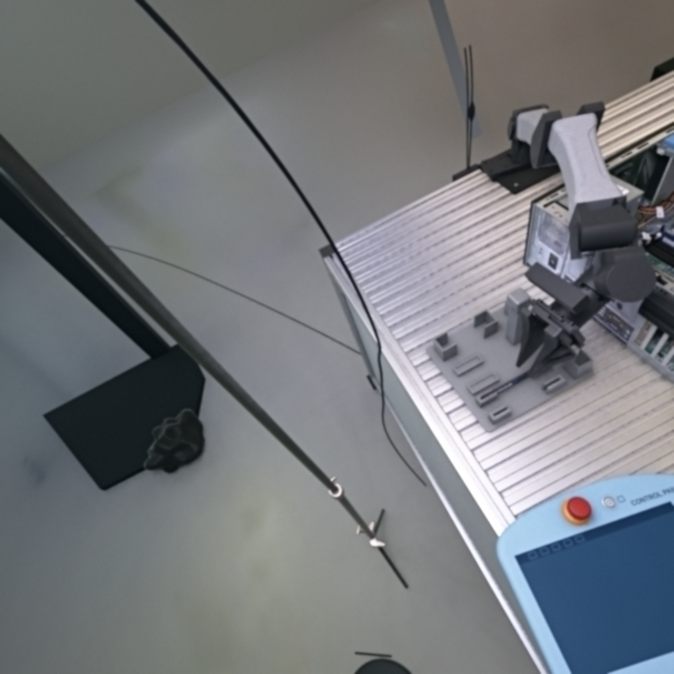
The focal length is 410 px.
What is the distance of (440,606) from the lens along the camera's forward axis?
127.1 centimetres

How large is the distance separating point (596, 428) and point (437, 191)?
72.4cm

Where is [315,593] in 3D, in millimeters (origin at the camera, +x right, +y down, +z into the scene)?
(-74, 866, 1381)

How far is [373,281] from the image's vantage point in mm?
997

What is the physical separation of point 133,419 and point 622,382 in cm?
197.3

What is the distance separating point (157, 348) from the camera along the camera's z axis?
2.120 metres

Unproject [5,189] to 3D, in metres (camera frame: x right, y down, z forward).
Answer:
(-1.120, -0.499, 1.380)

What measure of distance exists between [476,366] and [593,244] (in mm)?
292

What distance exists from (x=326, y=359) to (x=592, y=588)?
145.1cm

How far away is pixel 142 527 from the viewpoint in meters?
1.679

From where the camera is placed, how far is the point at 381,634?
1.270m

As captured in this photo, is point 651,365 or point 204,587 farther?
point 204,587

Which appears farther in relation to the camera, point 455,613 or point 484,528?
point 455,613

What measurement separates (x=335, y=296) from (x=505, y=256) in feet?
4.114

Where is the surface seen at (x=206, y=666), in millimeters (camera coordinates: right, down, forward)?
(-429, 1084, 1343)

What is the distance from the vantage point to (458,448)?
2.367 ft

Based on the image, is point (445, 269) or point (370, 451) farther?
point (370, 451)

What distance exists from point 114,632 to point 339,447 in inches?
41.09

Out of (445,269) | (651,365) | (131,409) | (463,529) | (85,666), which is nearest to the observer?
(651,365)

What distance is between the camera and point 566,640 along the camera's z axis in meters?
0.510

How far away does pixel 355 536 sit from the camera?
144.9 centimetres

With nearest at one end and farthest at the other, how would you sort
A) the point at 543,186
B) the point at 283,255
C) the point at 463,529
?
the point at 543,186 < the point at 463,529 < the point at 283,255

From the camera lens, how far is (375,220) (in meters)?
2.381
